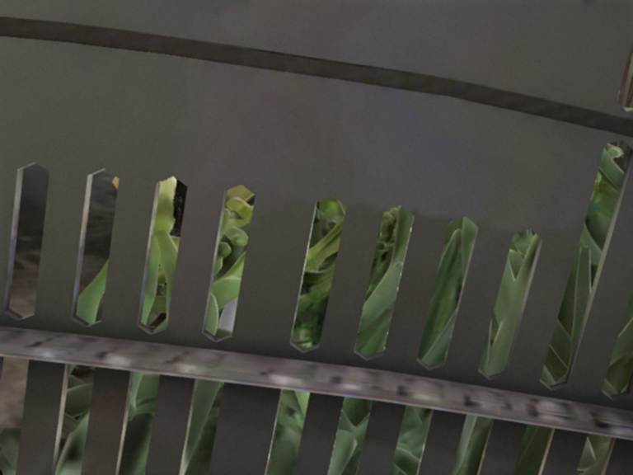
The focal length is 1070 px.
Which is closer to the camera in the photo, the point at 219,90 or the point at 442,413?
the point at 219,90

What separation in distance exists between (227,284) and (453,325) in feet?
0.754

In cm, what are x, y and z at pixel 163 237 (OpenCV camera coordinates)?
(-7.3, 0.0, 51.0)

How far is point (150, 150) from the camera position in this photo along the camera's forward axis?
241mm

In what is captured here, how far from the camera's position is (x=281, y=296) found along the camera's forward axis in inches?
9.97

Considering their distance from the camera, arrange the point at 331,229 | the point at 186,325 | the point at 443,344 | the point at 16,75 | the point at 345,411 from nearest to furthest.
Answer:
the point at 16,75 < the point at 186,325 < the point at 443,344 < the point at 345,411 < the point at 331,229

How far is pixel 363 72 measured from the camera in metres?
0.237

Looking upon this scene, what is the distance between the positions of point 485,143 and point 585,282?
0.609 ft

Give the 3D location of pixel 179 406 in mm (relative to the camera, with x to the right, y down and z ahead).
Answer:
(-34, 41, 261)

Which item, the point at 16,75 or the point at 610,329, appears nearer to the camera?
the point at 16,75

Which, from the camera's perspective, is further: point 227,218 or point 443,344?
point 227,218

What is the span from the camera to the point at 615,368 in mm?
381

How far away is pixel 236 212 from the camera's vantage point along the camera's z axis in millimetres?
587

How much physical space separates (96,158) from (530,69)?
9.9 centimetres

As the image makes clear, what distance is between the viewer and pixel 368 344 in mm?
422

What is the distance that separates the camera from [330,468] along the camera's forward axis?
333mm

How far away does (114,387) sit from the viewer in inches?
10.20

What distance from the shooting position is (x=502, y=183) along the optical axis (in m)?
0.245

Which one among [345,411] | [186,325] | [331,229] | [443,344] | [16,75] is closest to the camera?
[16,75]

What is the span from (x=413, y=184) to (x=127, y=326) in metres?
0.076

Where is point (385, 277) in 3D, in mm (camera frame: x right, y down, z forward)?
(29, 17, 447)

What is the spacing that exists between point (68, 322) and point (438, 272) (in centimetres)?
20.1

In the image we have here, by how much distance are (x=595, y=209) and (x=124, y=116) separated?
29.1cm
